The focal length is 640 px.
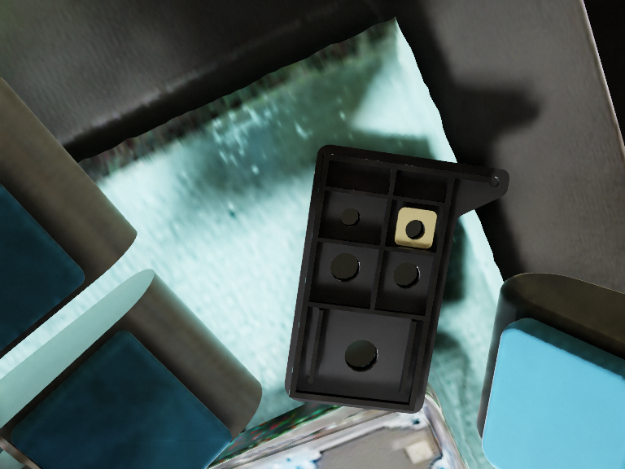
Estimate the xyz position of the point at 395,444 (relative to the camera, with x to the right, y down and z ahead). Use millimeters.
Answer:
(15, 39, 118)

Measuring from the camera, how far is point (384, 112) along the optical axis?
0.340ft

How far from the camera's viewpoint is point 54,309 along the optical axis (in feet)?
0.246

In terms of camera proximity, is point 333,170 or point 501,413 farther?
point 333,170

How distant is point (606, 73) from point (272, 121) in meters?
0.443

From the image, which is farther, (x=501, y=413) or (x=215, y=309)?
(x=215, y=309)

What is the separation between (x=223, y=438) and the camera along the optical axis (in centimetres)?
8.7

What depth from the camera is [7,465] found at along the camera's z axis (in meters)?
0.088

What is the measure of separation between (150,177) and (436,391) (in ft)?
0.215

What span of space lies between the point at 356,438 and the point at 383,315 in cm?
2.6

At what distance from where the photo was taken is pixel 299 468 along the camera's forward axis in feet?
0.388

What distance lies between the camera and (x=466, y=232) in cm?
11.1

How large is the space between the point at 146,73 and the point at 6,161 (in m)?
0.038

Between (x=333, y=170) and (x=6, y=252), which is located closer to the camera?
(x=6, y=252)

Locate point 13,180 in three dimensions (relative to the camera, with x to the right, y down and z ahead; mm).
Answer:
(-33, -6, 71)

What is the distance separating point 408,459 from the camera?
0.390 feet

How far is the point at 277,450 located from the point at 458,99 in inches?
2.77

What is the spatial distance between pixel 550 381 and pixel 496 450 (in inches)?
0.56

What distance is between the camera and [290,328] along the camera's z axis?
115mm

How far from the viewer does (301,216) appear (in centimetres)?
10.9

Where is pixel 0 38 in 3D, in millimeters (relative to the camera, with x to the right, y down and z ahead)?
(-49, -31, 101)
